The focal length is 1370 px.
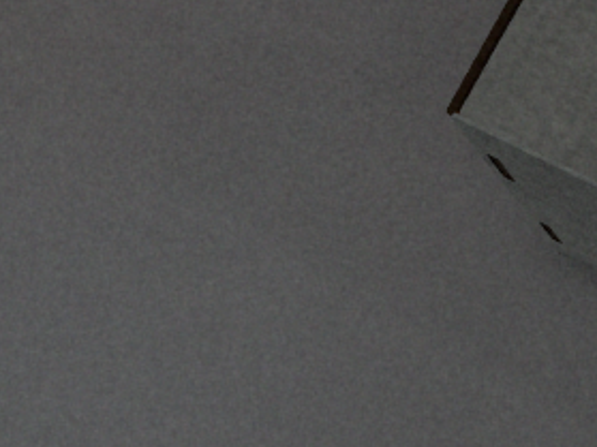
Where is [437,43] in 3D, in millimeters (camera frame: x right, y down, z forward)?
(56, -72, 545)

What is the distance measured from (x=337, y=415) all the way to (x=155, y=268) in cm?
10.0

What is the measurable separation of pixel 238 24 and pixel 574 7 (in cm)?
24.8

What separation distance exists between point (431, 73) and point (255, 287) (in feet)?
0.36

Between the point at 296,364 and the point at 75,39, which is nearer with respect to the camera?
the point at 296,364

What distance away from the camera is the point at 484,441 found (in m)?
0.50

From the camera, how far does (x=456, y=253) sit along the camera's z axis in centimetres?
52.0

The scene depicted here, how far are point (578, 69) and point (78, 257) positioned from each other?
28.5 cm

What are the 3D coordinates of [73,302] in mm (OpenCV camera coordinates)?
(-91, 32, 573)

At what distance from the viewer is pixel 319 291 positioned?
53.6 cm

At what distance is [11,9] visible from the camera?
623 mm

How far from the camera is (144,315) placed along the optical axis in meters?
0.56

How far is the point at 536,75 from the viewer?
353mm

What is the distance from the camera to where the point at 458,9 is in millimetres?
546

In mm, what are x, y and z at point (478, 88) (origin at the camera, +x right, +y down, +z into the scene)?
(47, -36, 358)

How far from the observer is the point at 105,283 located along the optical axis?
57.0cm

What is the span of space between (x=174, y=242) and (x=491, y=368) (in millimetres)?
143

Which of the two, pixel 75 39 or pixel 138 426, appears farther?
pixel 75 39

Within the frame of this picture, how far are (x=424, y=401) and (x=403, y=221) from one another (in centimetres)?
7.0

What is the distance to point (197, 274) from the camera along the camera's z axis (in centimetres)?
55.6
